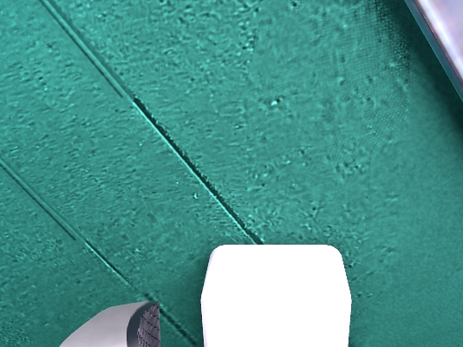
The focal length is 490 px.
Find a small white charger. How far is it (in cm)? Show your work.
Location: (265, 335)
Endpoints: (202, 321), (349, 321)
Size in pixels = 349 - 202 = 147 px
Real size ≈ 4.8 cm
Depth = focal length × real size / size in pixels = 490 × 4.8 / 147 = 16.0 cm
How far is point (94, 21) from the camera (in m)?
0.15
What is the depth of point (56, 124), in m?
0.16
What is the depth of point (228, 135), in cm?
16.0
